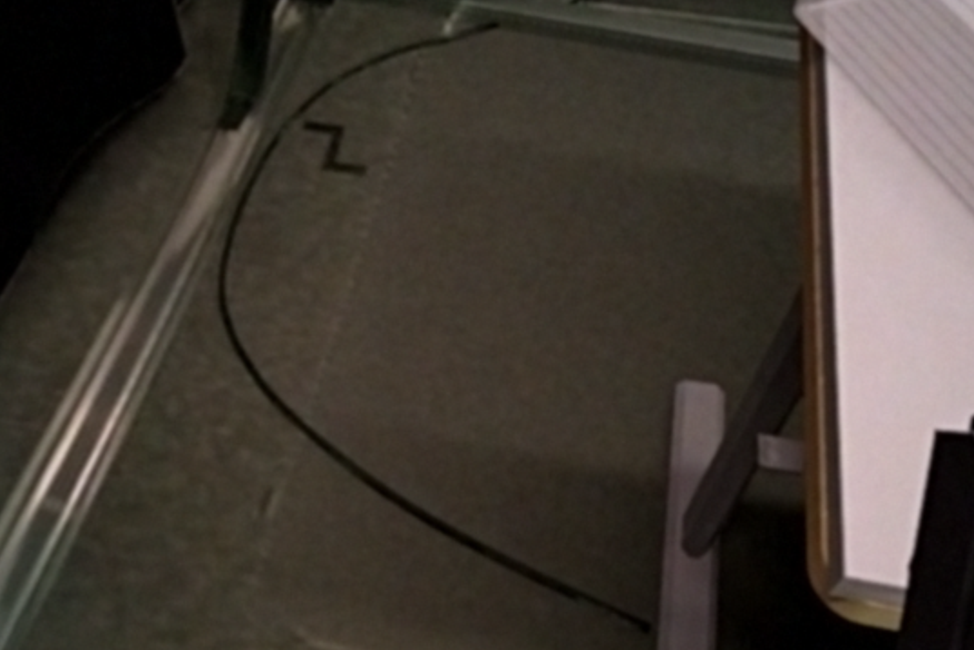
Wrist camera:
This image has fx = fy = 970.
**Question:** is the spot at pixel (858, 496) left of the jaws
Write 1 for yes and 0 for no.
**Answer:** 0

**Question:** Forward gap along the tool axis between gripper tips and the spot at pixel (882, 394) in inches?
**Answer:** 13.8 inches

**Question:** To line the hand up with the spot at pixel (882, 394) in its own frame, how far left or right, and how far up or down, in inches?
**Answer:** 7.5 inches right / 3.3 inches down

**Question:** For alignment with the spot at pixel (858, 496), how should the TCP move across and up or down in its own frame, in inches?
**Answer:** 6.6 inches right / 4.6 inches down

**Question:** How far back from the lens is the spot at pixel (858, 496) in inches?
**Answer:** 15.9 inches

